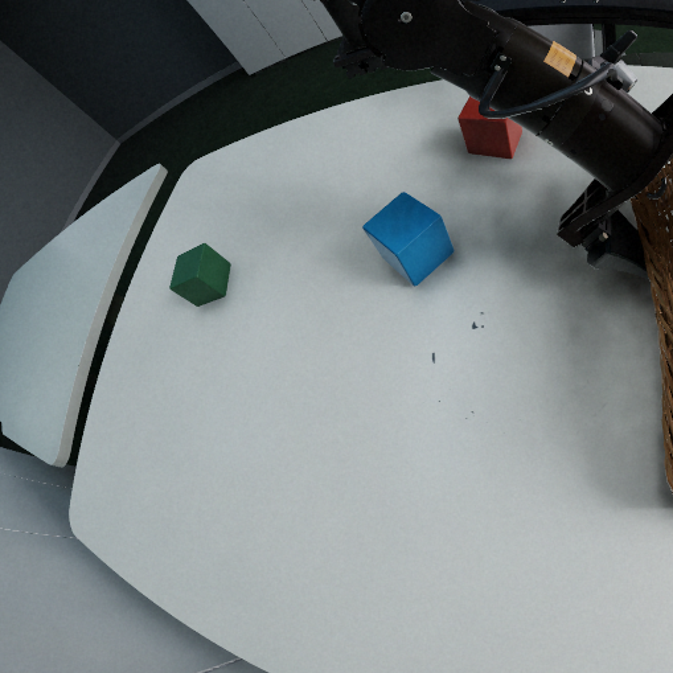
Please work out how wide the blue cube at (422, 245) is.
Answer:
I'd put it at 6.8 cm.
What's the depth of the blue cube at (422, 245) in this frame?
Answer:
The depth is 28.4 cm.
